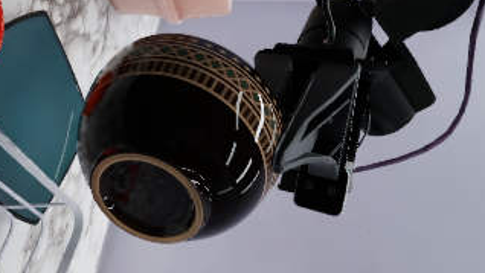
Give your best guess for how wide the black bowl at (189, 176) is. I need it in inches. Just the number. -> 3.8
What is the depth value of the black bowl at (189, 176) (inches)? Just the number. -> 5.3
